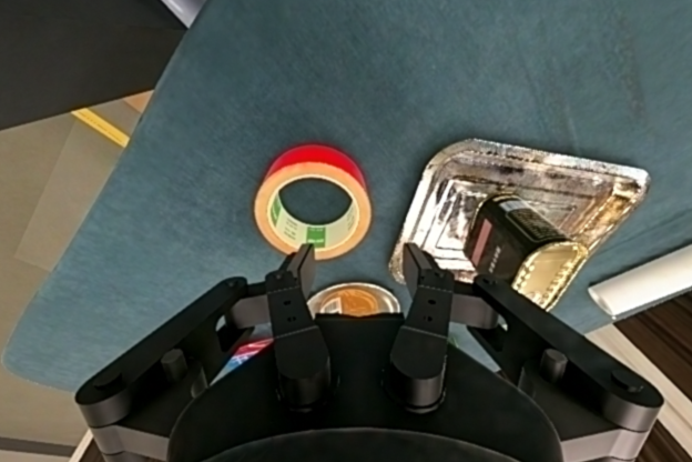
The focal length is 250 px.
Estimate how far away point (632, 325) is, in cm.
58.5
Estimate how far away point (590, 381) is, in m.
0.061
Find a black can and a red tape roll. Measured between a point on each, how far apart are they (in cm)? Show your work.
Black can: at (543, 265), depth ≈ 22.1 cm
Red tape roll: at (338, 241), depth ≈ 24.9 cm
Offset across the image ≈ 18.1 cm
Depth offset = 24.9 − 22.1 = 2.8 cm
Distance = √(offset across the image² + depth offset²) = √(18.1² + 2.8²) = 18.3 cm
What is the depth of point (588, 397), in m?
0.062
